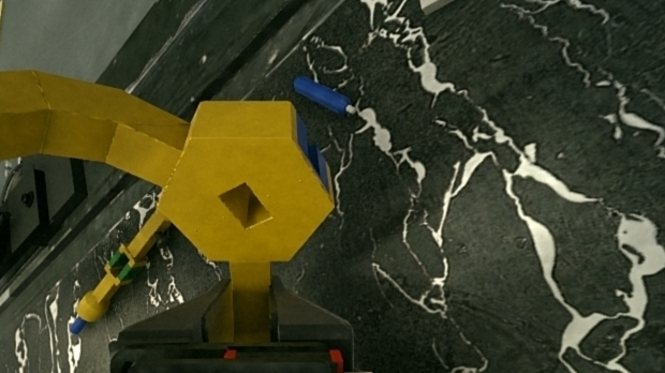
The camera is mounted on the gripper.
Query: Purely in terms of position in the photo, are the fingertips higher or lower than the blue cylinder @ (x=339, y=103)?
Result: lower
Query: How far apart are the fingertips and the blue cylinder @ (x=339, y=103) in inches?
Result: 4.5
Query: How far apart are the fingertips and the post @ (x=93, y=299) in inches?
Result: 7.5
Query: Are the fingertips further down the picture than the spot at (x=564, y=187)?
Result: yes
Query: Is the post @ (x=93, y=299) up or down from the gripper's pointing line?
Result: down
